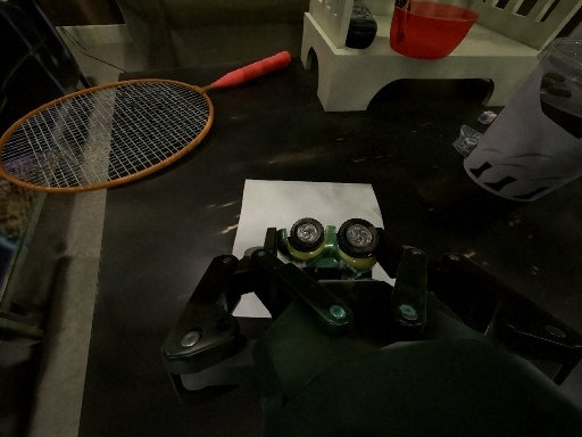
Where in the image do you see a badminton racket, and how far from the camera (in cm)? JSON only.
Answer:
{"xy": [273, 60], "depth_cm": 45.0}

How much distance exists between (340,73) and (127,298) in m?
0.407

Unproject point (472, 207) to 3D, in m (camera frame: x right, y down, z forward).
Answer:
(0.184, -0.011, 0.212)

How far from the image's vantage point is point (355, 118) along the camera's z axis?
0.376 metres

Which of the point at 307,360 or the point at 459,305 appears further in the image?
the point at 459,305

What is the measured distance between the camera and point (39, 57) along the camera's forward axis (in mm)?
793

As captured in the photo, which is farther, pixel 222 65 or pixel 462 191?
pixel 222 65

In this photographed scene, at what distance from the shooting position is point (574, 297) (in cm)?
20.2

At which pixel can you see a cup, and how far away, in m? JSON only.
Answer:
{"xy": [532, 167], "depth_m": 0.161}

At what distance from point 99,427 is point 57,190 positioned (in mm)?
248

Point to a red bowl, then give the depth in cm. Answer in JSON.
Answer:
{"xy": [431, 41], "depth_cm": 29.3}

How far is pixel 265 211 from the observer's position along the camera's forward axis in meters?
0.244

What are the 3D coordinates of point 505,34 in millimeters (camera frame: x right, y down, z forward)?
(437, -375, 426)

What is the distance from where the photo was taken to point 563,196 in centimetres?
28.4

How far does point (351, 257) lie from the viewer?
150 mm

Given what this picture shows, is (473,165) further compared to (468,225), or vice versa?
(468,225)

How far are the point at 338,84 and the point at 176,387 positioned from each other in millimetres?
413

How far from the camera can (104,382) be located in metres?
0.150

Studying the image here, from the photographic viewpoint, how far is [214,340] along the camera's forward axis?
0.223 ft

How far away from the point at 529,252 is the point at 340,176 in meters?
0.223
